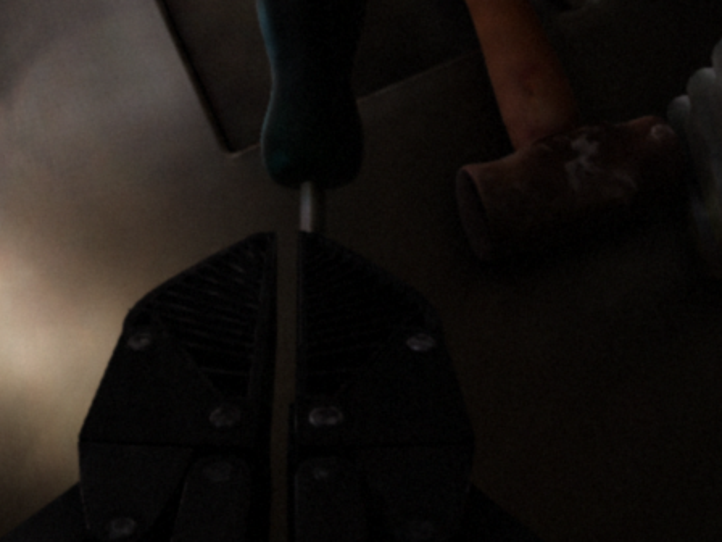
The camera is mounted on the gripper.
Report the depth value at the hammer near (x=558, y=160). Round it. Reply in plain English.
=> Roughly 23 centimeters from the viewpoint.
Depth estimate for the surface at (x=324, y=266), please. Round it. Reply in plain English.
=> The camera is 14 centimeters from the surface at (x=324, y=266).
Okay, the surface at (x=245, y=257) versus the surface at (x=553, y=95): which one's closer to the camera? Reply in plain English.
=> Pretty sure it's the surface at (x=245, y=257).
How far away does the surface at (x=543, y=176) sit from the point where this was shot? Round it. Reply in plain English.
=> I'd estimate 23 centimeters.
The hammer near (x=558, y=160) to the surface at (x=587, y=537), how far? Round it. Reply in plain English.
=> approx 13 centimeters
